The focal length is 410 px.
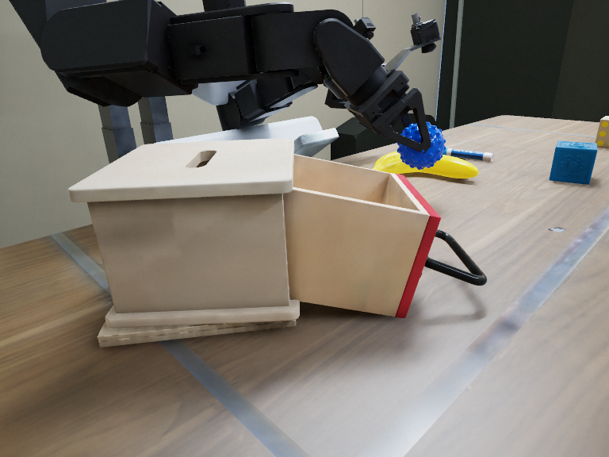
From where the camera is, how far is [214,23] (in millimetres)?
470

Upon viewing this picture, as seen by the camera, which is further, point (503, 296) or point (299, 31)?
point (299, 31)

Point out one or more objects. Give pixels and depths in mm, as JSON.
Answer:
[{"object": "light wooden box", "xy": [223, 251], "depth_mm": 300}, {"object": "wooden board", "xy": [187, 332], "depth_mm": 319}, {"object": "blue block", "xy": [567, 155], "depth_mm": 632}, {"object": "blue spiky ball", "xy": [412, 159], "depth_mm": 538}, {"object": "open wooden drawer", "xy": [353, 259], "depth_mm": 314}, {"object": "blue marker", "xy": [480, 157], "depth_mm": 778}]

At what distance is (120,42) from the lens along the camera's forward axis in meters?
0.479

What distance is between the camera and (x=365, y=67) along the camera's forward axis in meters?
0.471

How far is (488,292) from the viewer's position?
366 mm

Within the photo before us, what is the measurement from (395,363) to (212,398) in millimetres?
124

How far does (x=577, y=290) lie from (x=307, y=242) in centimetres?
24.7

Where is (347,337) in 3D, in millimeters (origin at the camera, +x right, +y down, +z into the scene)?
(33, 83, 315)

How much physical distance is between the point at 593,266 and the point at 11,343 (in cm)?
51.6

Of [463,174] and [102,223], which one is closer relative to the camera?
[102,223]

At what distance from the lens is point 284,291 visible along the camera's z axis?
1.029 feet

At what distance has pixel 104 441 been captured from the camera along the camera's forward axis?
237 mm

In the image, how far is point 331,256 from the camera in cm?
31.3

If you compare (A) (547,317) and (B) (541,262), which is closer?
(A) (547,317)

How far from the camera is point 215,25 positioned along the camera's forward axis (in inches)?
18.55

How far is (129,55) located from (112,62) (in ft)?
0.083

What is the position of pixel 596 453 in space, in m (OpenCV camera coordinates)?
(0.154, 0.119, 0.219)
